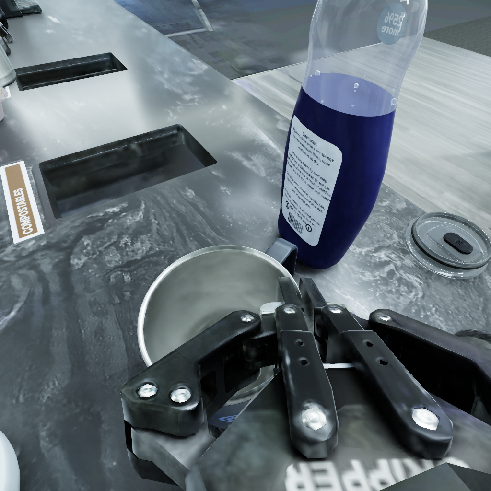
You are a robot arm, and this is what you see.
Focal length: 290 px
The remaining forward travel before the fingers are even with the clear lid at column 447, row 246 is 15.3 centimeters.
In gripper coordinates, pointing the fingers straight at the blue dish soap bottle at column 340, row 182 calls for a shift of 4.7 centimeters right and 5.8 centimeters up.
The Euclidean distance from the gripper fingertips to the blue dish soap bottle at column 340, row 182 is 10.6 centimeters.
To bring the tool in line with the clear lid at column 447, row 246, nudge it right.
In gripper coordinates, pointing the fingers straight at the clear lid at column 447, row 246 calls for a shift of 19.8 centimeters right and 1.8 centimeters down.
